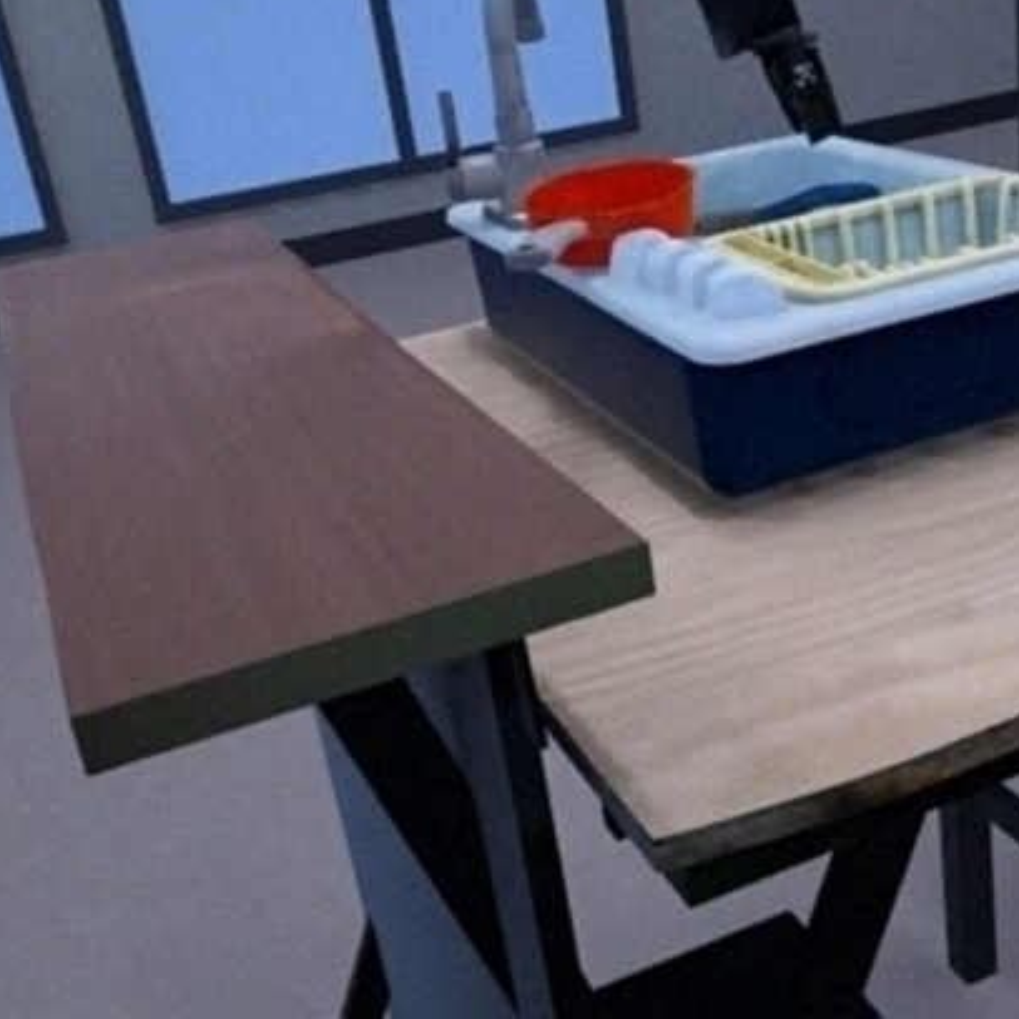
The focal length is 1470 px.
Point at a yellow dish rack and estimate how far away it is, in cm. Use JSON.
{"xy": [844, 284], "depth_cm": 62.9}
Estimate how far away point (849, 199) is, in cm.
88.3
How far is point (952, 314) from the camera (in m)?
0.652
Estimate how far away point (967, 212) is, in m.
0.783
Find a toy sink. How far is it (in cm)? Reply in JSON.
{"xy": [686, 357], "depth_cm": 62.2}
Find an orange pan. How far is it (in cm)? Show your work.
Position in the image: (576, 209)
Edges: (527, 219), (695, 207)
Size in pixels = sqrt((695 - 527)**2 + (219 - 207)**2) = 168 px
Real size ~ 8.5 cm
Depth = focal length * real size / size in pixels = 1470 * 8.5 / 168 = 74.4 cm
